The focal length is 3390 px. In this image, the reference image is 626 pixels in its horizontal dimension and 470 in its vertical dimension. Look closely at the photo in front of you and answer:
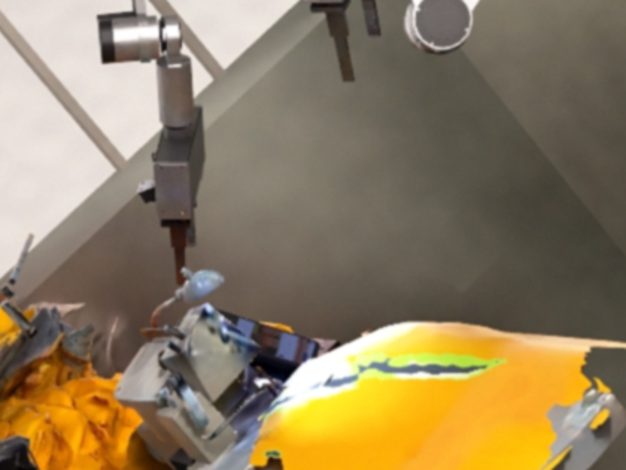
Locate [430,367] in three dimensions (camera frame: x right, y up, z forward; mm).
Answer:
(134, -152, 3876)

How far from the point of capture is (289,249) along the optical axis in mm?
4789

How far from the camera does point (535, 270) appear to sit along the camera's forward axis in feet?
16.18

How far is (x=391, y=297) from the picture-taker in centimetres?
484.8

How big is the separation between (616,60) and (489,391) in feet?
4.35

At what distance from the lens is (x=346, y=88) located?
15.811 ft

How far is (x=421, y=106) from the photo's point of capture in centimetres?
486.3

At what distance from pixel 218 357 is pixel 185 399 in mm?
67

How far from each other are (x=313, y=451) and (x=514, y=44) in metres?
1.24

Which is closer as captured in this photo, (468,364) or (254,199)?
(468,364)

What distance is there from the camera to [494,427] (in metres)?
3.66

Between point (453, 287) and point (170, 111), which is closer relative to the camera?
point (170, 111)

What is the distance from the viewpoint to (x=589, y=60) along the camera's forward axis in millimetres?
4965

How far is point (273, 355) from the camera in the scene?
165.69 inches

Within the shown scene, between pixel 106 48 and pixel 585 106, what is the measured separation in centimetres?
107.1

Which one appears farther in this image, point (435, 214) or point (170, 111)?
point (435, 214)

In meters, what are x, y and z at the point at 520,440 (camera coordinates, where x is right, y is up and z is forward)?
(0.222, -0.220, 3.614)
